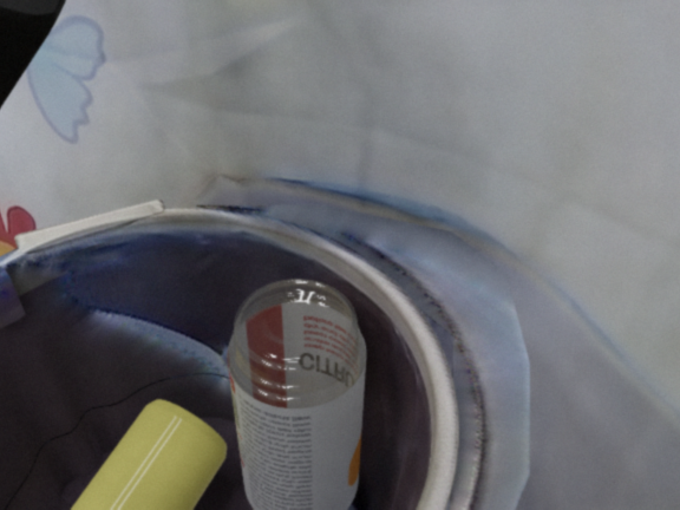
Which is closer: the surface at (597, 143), the surface at (430, 163)? Answer in a sentence.
Between the surface at (597, 143) and the surface at (430, 163), the lens is nearest to the surface at (597, 143).
Which is closer: the surface at (223, 4), the surface at (494, 39)? Answer in a sentence.
Between the surface at (223, 4) and the surface at (494, 39), the lens is nearest to the surface at (494, 39).
Which is closer: the surface at (242, 152), the surface at (185, 2)? Answer in a sentence.
Between the surface at (242, 152) and the surface at (185, 2), the lens is nearest to the surface at (185, 2).
Please report the distance between the lens and the surface at (463, 79). Answer in a sentence.
In camera coordinates, the surface at (463, 79) has a depth of 32.9 cm.
